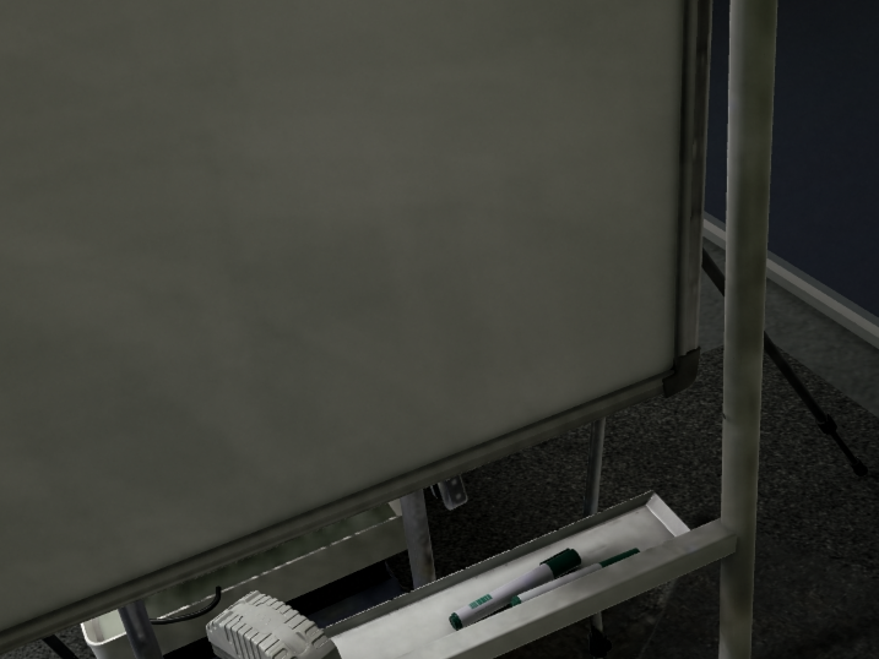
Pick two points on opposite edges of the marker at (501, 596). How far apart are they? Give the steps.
Real size ~ 11.3 cm
Edges: (451, 624), (551, 569)
Size in pixels = sqrt((551 - 451)**2 + (624 - 569)**2) = 114 px
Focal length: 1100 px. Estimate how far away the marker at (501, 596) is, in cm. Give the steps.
Depth = focal length * real size / size in pixels = 1100 * 11.3 / 114 = 109.0 cm
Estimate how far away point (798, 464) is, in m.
2.03
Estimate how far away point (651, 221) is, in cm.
84.8
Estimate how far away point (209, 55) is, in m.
0.66
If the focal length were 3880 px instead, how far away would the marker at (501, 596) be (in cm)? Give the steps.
Depth = focal length * real size / size in pixels = 3880 * 11.3 / 114 = 384.6 cm
